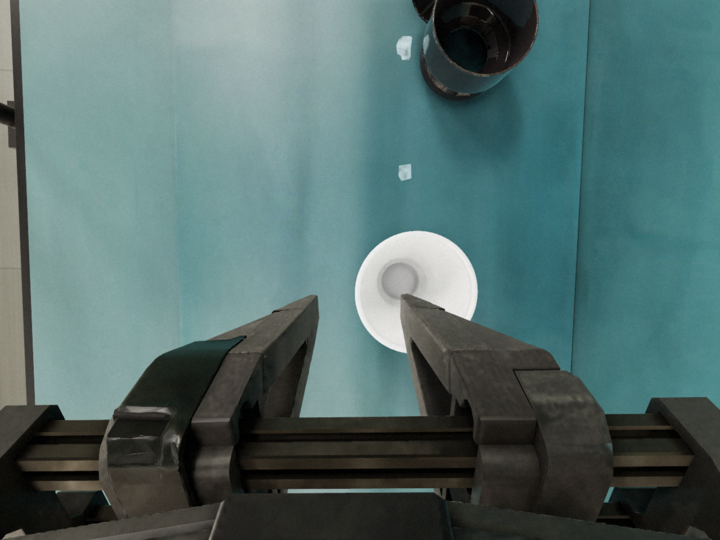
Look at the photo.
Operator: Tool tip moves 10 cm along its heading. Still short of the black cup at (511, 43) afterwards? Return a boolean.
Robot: true
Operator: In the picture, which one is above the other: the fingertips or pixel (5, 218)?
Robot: pixel (5, 218)
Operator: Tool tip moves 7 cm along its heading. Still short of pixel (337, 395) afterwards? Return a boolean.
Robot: true
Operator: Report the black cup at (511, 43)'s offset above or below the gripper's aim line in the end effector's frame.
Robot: 10.5 cm up
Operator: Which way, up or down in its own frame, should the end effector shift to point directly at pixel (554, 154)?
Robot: up
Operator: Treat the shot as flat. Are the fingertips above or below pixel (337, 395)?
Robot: above
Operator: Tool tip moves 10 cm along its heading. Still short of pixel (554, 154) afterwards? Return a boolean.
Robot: true
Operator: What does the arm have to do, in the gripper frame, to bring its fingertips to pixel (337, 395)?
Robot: 2.1 cm left; 16.6 cm down; 11.2 cm forward
